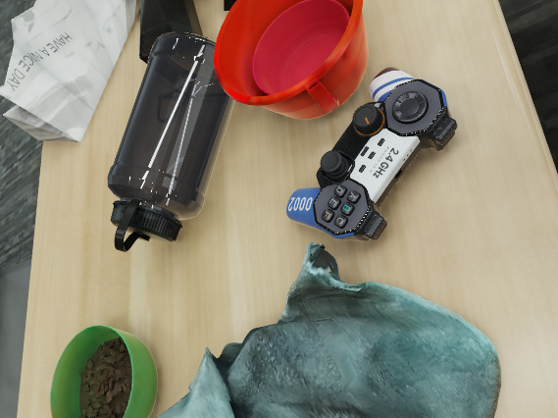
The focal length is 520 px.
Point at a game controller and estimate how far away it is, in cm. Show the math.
Location: (411, 112)
Edge pixels: (325, 232), (430, 83)
Size in pixels = √((430 - 325)² + (232 - 83)²) = 182 px
True size ≈ 13.9 cm
Distance from the camera = focal length × true size / size in pixels = 520 × 13.9 / 182 = 39.7 cm
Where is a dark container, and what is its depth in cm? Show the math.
Location: (186, 94)
Edge pixels: (149, 207), (205, 37)
Size in pixels = √((205 - 149)² + (207 - 37)²) = 179 px
True size ≈ 17.2 cm
Distance from the camera = focal length × true size / size in pixels = 520 × 17.2 / 179 = 50.0 cm
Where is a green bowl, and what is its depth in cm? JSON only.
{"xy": [66, 365], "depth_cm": 55.8}
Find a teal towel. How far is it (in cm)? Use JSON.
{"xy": [348, 367], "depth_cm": 37.5}
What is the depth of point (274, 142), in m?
0.53
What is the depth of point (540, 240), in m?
0.36
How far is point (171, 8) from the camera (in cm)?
62.1
